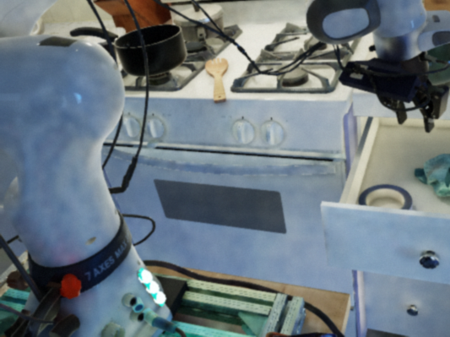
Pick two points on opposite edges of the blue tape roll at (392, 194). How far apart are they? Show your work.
Physical span: about 10.2 cm
Opposite edges: (361, 193), (411, 198)
Span in the image = sqrt((411 - 361)^2 + (198 - 193)^2) = 50 px
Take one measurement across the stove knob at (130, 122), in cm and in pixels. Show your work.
Physical span: about 5.6 cm
Opposite edges: (130, 115), (130, 136)
Span in the image = 136 - 115 = 21 px
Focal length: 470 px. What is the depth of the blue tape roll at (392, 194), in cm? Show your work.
Distance from the camera = focal length * physical span / span in the image = 470 * 10.2 / 50 = 95.9 cm
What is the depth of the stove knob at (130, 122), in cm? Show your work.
Distance from the camera = focal length * physical span / span in the image = 470 * 5.6 / 21 = 125.3 cm
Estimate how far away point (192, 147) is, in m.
1.244
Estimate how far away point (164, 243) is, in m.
1.493
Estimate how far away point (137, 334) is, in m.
0.602
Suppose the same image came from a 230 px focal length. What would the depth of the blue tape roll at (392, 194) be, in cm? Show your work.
Distance from the camera = focal length * physical span / span in the image = 230 * 10.2 / 50 = 46.9 cm
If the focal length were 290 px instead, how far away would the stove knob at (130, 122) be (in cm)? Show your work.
Distance from the camera = focal length * physical span / span in the image = 290 * 5.6 / 21 = 77.3 cm
